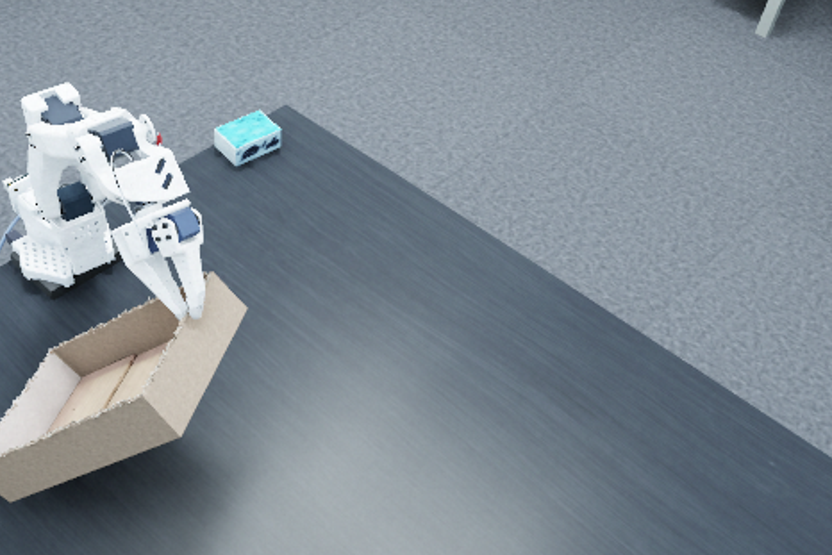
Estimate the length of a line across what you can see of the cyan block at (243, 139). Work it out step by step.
Actual size ≈ 8.0 cm
Edges: (220, 149), (276, 125)
Apparent size = √((276 - 220)² + (149 - 125)²) = 61 px
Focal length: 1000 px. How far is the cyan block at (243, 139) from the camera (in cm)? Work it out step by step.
Distance = focal length × actual size / apparent size = 1000 × 8.0 / 61 = 131.1 cm
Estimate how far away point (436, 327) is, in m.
1.15
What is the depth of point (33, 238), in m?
1.14
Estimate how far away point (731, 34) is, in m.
2.45
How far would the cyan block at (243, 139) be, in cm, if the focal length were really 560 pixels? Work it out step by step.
Distance = focal length × actual size / apparent size = 560 × 8.0 / 61 = 73.4 cm
